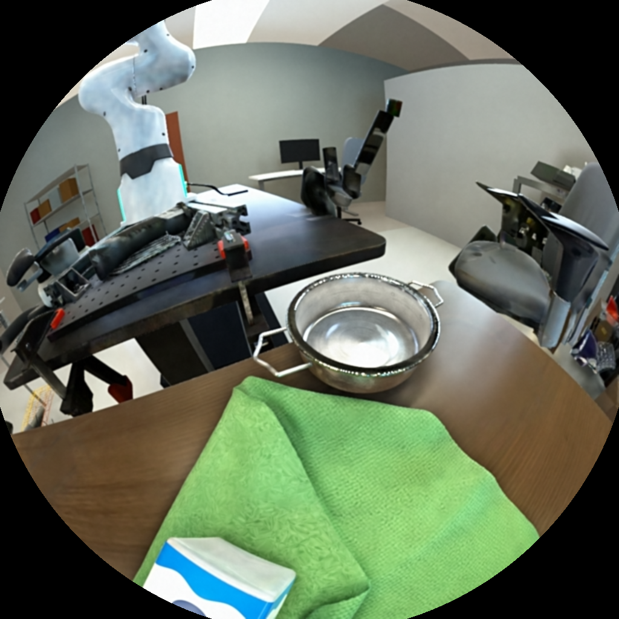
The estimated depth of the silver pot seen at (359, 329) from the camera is 16.8 centimetres.
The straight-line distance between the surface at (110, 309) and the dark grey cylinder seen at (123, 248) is 10.4 centimetres.
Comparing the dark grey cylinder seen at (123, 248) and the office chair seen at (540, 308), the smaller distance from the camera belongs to the dark grey cylinder.
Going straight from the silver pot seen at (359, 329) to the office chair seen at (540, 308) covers 69.4 centimetres.
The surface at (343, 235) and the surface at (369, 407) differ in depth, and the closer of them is the surface at (369, 407).
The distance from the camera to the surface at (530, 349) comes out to 12.8 centimetres.
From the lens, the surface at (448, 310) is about 17.9 centimetres away.
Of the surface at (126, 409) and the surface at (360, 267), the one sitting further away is the surface at (360, 267).
